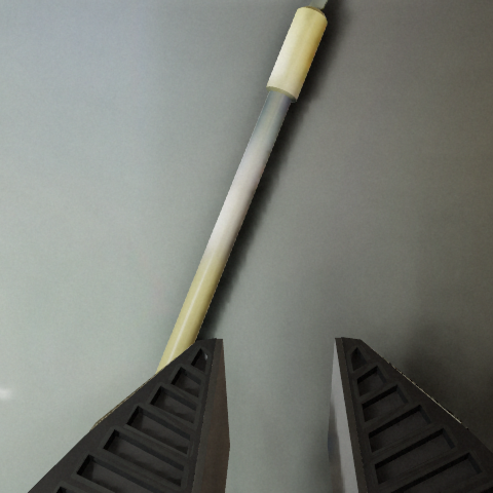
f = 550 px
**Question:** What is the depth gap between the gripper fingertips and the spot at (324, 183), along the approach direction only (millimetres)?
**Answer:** approximately 55 millimetres

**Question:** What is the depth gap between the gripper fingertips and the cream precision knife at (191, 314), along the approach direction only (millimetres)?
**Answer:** approximately 30 millimetres

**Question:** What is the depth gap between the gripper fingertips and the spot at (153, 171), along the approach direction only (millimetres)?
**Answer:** approximately 56 millimetres

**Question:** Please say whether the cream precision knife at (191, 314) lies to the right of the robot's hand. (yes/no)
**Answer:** no

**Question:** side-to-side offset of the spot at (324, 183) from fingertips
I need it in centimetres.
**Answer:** right by 1.1 centimetres

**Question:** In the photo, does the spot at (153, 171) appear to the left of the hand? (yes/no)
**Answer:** yes

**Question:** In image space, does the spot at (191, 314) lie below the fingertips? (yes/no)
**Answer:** no

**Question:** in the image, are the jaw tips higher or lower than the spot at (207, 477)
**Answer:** higher

